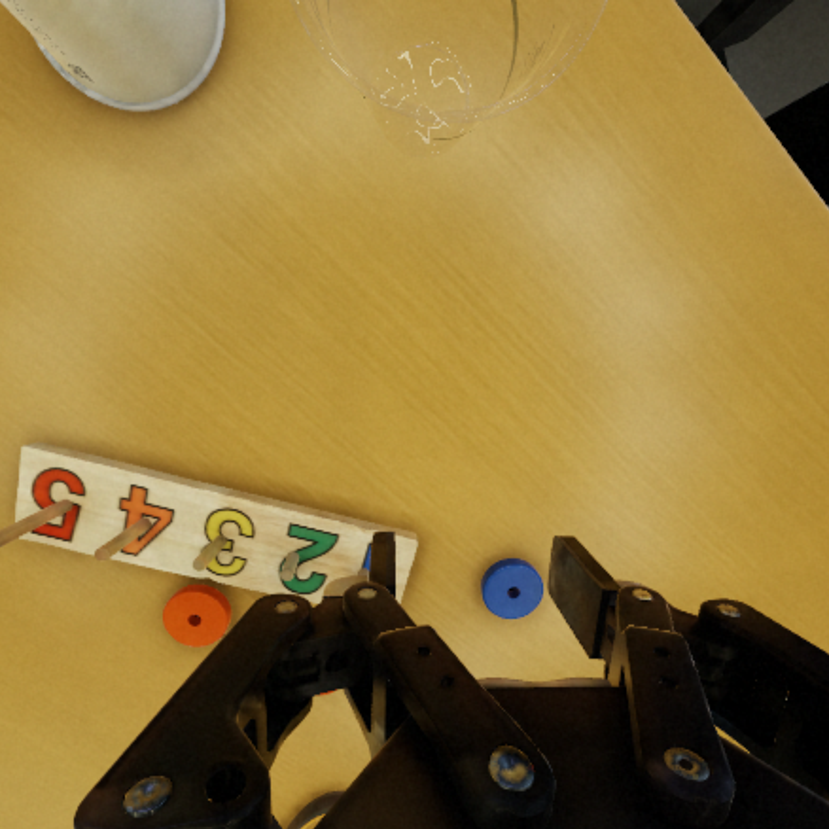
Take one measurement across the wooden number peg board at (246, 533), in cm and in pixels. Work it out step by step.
Real span: about 21.5 cm
Edge pixels: (17, 496), (412, 561)
Apparent span = sqrt((412 - 17)^2 + (561 - 496)^2) = 400 px
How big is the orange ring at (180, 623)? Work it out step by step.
Real span: about 3.8 cm
Edge pixels: (163, 616), (230, 616)
Apparent span = 230 - 163 = 67 px
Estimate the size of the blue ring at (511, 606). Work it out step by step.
Real span: about 3.7 cm
Edge pixels: (481, 588), (542, 588)
Apparent span = 542 - 481 = 61 px
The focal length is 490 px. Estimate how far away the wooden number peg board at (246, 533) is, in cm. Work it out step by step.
Depth = focal length * real span / apparent span = 490 * 21.5 / 400 = 26.3 cm
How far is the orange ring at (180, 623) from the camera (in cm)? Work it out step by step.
Depth = focal length * real span / apparent span = 490 * 3.8 / 67 = 27.8 cm
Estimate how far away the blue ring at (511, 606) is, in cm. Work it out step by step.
Depth = focal length * real span / apparent span = 490 * 3.7 / 61 = 29.7 cm
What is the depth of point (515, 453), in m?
0.284
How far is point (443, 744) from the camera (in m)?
0.073
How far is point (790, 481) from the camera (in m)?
0.299
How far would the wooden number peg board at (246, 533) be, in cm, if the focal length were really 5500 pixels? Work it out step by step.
Depth = focal length * real span / apparent span = 5500 * 21.5 / 400 = 295.6 cm
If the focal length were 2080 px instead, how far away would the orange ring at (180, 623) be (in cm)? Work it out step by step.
Depth = focal length * real span / apparent span = 2080 * 3.8 / 67 = 118.0 cm
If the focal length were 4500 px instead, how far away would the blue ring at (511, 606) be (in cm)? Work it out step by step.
Depth = focal length * real span / apparent span = 4500 * 3.7 / 61 = 273.0 cm
